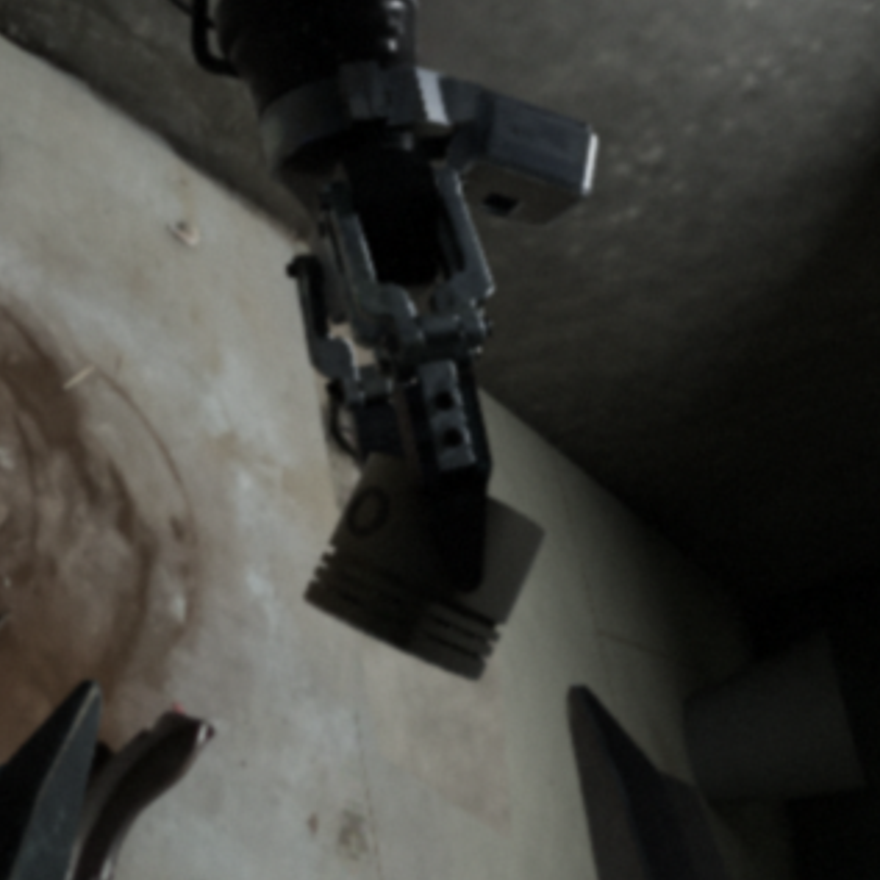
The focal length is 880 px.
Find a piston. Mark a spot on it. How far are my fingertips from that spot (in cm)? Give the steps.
Where the fingertips would meet: at (333, 672), depth ≈ 16.1 cm
Piston: at (431, 617), depth ≈ 24.3 cm
Forward = object depth - fingertip depth = 24.3 - 16.1 = 8.2 cm
Right of the fingertips ≈ 2.6 cm
Down from the fingertips ≈ 0.5 cm
Distance = √(forward² + right² + down²) = √(8.2² + 2.6² + 0.5²) = 8.6 cm
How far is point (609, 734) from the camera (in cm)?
13.5
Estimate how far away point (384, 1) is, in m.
0.25
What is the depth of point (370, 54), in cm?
24.7
